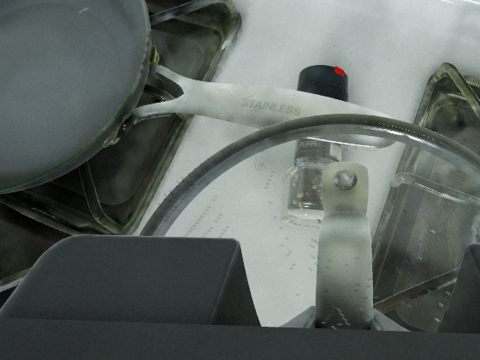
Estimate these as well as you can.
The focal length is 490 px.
(1) Based on this wrist cam shot, is the grate at (50,223) left of where the TCP is now?
Solution: Yes
(2) how far ahead along the gripper direction is the grate at (50,223)
Answer in centimeters.
Solution: 17.0 cm
